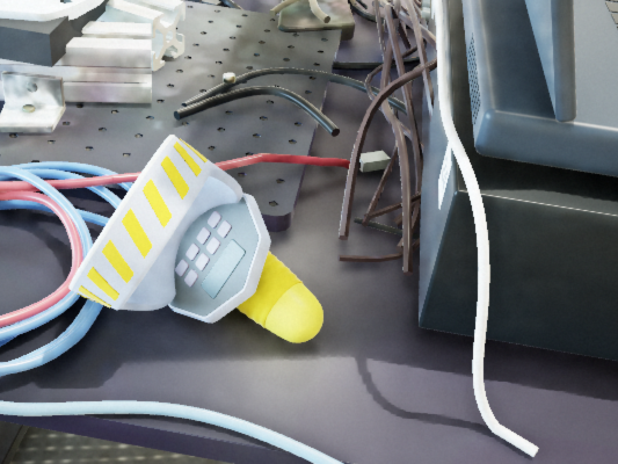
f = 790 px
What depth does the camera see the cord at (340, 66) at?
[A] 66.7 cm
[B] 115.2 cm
A
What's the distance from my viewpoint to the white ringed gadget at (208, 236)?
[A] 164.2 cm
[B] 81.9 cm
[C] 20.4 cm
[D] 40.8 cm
D
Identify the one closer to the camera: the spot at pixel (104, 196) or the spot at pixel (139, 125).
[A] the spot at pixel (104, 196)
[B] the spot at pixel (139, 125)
A
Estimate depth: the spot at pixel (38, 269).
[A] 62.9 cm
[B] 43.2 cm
B
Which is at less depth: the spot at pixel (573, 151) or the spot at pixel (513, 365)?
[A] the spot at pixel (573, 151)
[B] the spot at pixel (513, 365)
A
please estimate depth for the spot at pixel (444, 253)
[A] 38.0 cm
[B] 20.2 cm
A
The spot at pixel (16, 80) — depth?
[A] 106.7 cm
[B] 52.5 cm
B
